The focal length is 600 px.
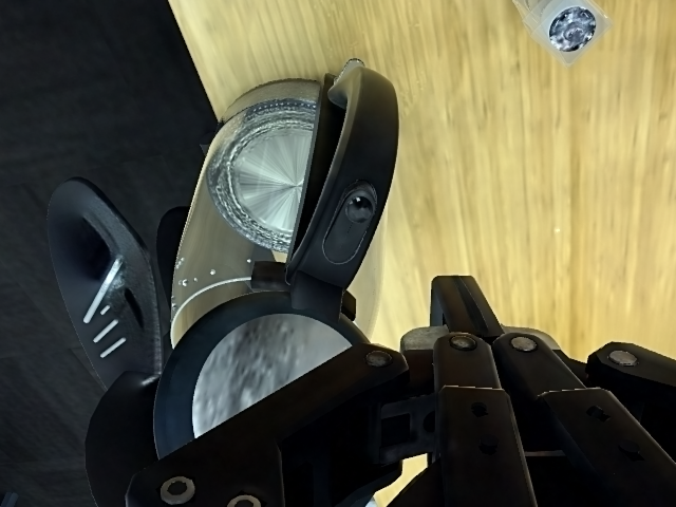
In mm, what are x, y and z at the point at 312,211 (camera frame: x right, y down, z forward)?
(-15, -25, 353)

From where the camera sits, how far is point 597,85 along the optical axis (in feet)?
1.587

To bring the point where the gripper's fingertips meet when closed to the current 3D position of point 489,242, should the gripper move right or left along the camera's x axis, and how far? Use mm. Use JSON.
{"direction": "right", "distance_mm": 118}

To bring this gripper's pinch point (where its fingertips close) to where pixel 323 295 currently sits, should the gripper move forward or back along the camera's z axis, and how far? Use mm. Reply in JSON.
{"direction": "forward", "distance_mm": 143}

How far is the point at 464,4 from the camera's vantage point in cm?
44.8

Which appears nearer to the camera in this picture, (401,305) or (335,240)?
(335,240)

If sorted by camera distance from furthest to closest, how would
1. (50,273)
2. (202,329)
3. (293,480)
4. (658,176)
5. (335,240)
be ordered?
(50,273), (658,176), (335,240), (202,329), (293,480)

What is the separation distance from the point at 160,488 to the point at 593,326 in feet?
2.158

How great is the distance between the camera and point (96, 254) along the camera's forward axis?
0.795 metres

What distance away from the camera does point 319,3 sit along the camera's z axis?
17.79 inches

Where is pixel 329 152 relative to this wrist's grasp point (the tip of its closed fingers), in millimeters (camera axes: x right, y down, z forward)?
(-39, -82, 227)

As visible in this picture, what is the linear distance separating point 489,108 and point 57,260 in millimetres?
605

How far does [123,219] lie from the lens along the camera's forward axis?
768 millimetres

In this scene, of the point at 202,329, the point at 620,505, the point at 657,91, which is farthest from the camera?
the point at 657,91

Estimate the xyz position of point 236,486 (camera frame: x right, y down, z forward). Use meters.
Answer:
(-0.015, 0.033, 0.086)

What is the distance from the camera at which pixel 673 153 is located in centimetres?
52.1

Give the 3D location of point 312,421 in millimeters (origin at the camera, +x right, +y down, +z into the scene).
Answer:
(-4, 28, 101)

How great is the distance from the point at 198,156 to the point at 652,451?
1455 millimetres

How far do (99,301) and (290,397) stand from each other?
0.810 metres

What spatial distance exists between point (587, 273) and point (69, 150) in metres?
1.282

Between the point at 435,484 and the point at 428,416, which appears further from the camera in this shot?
the point at 428,416

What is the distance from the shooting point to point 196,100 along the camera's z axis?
1.367 metres

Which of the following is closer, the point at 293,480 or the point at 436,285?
the point at 293,480

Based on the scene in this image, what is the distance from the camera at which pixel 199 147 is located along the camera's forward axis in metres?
1.446

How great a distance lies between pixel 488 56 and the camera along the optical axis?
0.472m

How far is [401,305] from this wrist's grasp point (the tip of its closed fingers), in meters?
0.489

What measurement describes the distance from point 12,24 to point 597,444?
1483 mm
